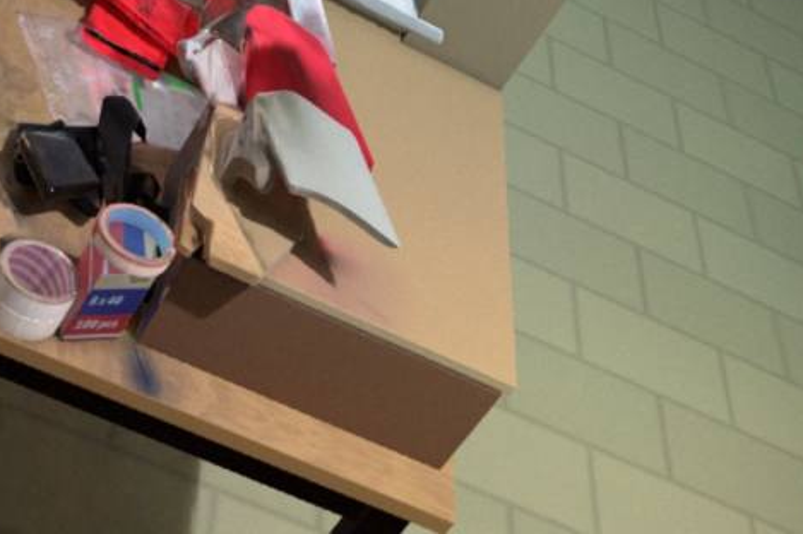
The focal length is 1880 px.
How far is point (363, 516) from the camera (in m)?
2.167
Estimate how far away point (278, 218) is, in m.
2.073
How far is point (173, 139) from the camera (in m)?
2.385
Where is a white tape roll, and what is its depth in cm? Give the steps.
Pixel: (29, 307)
Edge pixels: (6, 331), (54, 246)
Size in pixels = √((54 − 6)² + (331 − 246)²) = 98 px
Actual size ≈ 10.8 cm
Distance = focal length × actual size ÷ size in pixels = 1880 × 10.8 ÷ 98 = 207.2 cm
